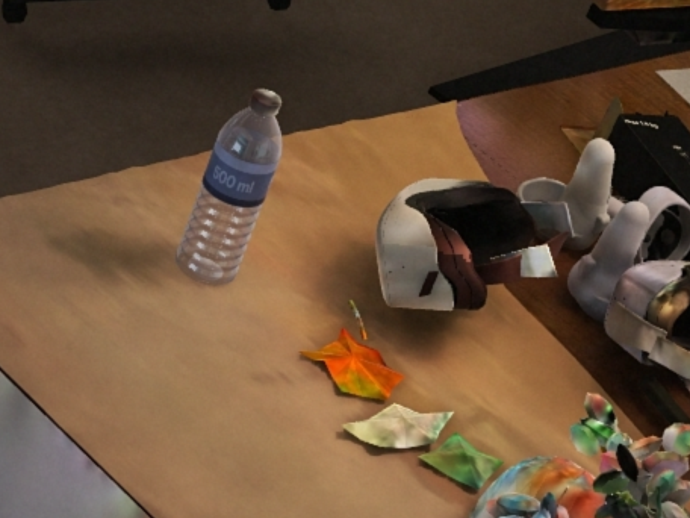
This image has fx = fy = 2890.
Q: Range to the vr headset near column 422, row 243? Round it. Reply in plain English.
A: Maybe 275 centimeters.
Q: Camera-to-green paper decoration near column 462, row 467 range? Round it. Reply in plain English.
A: Maybe 262 centimeters.
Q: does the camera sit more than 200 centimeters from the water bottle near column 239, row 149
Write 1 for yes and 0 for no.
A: 1
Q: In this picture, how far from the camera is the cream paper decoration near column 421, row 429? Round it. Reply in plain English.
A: 264 centimeters, roughly.
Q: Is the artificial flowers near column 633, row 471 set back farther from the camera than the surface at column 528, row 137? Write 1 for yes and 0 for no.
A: 0
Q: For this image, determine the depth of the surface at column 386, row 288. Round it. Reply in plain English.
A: Approximately 277 centimeters.
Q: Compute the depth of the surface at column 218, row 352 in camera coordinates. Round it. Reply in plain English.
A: Roughly 266 centimeters.
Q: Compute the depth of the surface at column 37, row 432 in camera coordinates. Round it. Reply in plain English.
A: Close to 251 centimeters.
